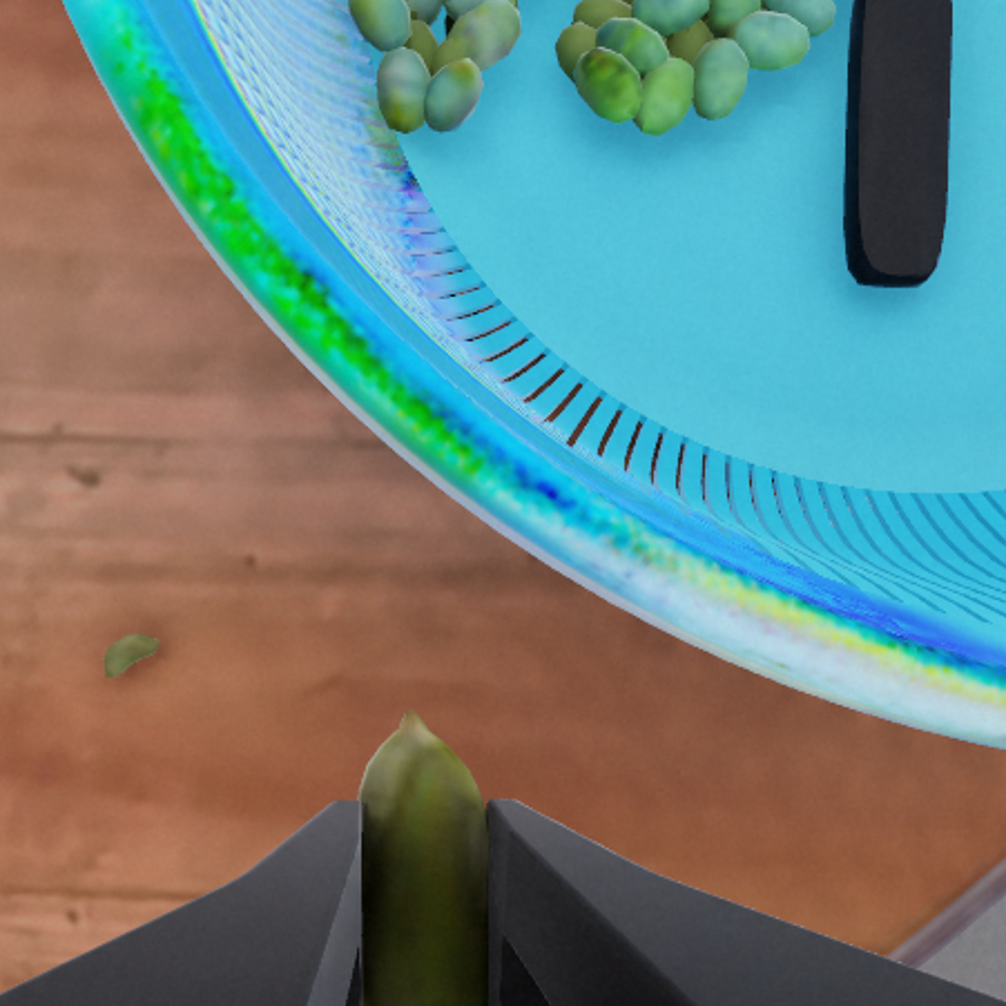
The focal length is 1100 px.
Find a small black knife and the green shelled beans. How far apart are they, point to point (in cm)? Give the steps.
Small black knife: pixel (888, 21), depth ≈ 19.2 cm
Green shelled beans: pixel (683, 50), depth ≈ 19.5 cm
Difference across the image ≈ 3.5 cm
Depth difference = 19.5 − 19.2 = 0.3 cm
Distance = √(difference across the image² + depth difference²) = √(3.5² + 0.3²) = 3.5 cm
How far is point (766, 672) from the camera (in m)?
0.114
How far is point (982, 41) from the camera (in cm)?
20.2
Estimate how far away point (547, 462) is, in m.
0.108
